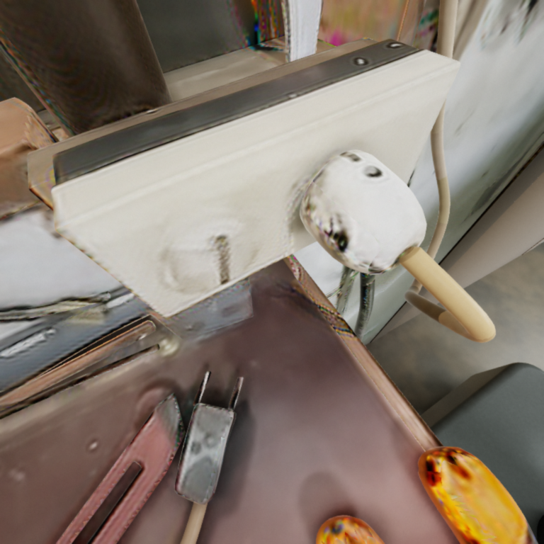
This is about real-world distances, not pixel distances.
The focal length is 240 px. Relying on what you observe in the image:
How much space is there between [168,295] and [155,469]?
0.323ft

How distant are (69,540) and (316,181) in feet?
0.630

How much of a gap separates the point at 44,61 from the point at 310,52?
14.4cm

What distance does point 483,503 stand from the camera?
0.093m

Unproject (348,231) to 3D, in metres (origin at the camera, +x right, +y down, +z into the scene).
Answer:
(0.023, -0.012, 0.074)

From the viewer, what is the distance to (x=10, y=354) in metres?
0.150

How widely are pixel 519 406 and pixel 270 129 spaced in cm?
91.7

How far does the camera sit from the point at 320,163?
0.086m

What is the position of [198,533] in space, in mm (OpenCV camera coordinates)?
(-33, 118, 110)

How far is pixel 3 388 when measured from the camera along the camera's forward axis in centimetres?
15.5

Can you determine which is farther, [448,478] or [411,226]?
[448,478]

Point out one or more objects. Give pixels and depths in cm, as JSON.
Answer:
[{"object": "white plug", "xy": [368, 241], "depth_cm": 7.2}, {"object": "cream power outlet box", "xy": [135, 188], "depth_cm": 6.3}, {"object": "long brown bar", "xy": [146, 326], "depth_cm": 16.3}, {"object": "grey plug", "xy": [202, 439], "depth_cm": 12.1}, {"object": "red slotted bracket", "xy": [167, 422], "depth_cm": 13.5}]

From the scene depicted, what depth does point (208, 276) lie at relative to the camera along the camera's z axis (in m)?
0.100

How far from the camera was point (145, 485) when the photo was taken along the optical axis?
0.399 ft

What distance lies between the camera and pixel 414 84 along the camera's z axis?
82mm

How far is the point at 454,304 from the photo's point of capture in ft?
0.241

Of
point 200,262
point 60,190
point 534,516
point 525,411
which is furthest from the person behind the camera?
point 525,411

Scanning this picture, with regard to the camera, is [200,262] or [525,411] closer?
[200,262]
